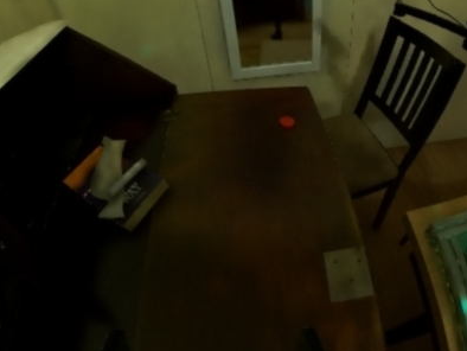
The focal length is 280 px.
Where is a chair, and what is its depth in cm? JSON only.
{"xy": [362, 147], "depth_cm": 90.0}
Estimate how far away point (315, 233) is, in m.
0.395
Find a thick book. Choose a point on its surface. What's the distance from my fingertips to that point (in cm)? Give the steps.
Where the fingertips would meet: at (211, 331), depth ≈ 11.8 cm
Thick book: at (133, 206), depth ≈ 44.0 cm
Forward = object depth − fingertip depth = 44.0 − 11.8 = 32.2 cm
Right of the fingertips ≈ -12.1 cm
Down from the fingertips ≈ 0.5 cm
Straight-line distance = √(forward² + right² + down²) = √(32.2² + (-12.1)² + 0.5²) = 34.4 cm
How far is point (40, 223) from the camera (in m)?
0.467
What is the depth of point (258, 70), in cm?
112.2
